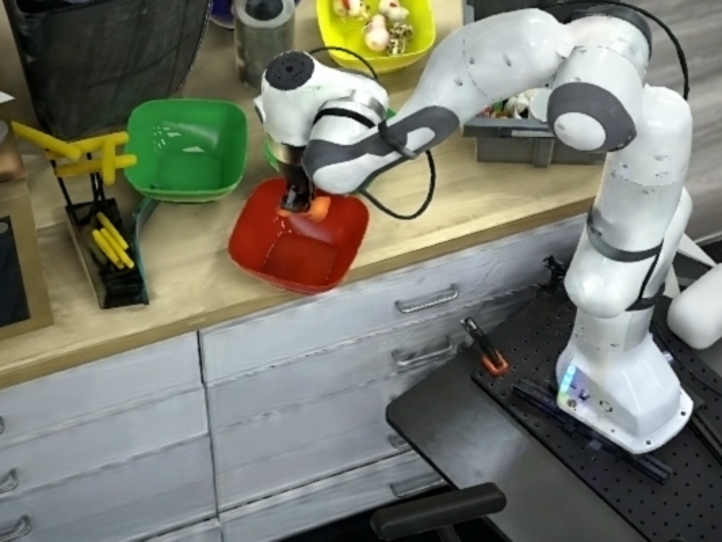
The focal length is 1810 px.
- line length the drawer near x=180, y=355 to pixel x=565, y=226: 0.67 metres.
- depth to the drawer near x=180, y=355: 2.92 metres.
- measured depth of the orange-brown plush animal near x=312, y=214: 2.82 metres.
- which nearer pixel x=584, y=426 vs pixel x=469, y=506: Pixel x=469, y=506.
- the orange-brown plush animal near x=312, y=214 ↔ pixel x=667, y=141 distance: 0.67 metres.
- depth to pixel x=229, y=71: 3.15 metres.
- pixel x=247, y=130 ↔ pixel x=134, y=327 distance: 0.38 metres.
